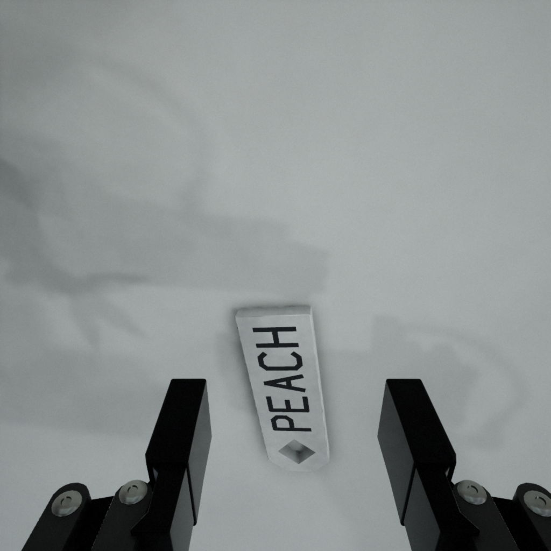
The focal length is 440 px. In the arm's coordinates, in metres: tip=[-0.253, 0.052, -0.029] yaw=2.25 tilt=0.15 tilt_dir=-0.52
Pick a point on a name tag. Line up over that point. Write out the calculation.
Name tag: at (294, 395)
Going straight down, the gripper lands at: (314, 279)
Offset right in the image ≈ -0.006 m
Offset up in the image ≈ -0.048 m
Image right, in the arm's axes = (cos(yaw), sin(yaw)) = (cos(2.25), sin(2.25)) = (-0.628, 0.778)
Image up, in the arm's axes = (-sin(yaw), cos(yaw)) = (-0.778, -0.628)
Move = offset right * image right + offset up * image up = -0.006 * (-0.628, 0.778) + (-0.048) * (-0.778, -0.628) = (0.041, 0.025) m
Target = tip + move = (-0.253, 0.052) + (0.041, 0.025) = (-0.212, 0.077) m
Distance to move = sqrt(0.041^2 + 0.025^2) = 0.048 m
Lined up before moving (within 0.02 m)? 0.048 >= 0.02, so no
